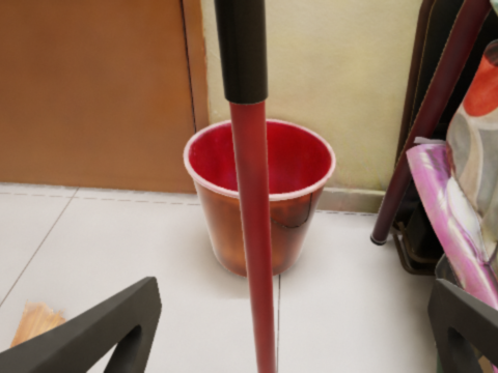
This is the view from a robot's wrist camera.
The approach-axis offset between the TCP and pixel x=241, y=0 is 7.5cm.
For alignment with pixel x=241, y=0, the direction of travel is left.
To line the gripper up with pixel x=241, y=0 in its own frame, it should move 2.2cm to the left and 8.8cm up.
